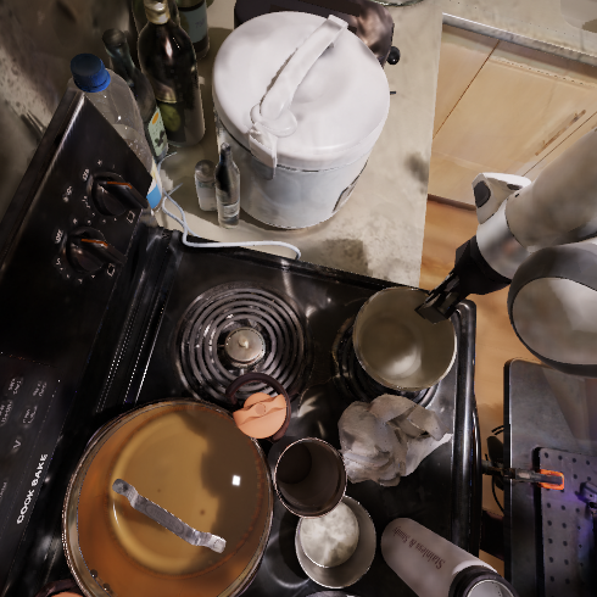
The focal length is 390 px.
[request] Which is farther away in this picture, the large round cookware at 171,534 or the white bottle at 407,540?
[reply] The white bottle.
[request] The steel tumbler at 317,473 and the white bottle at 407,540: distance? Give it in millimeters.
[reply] 138 millimetres.
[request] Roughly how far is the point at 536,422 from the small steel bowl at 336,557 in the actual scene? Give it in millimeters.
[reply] 419 millimetres.
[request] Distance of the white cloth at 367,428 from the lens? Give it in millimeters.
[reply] 530 millimetres.
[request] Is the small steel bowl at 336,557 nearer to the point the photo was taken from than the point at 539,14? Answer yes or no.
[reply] Yes.
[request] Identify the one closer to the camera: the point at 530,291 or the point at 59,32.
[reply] The point at 530,291.
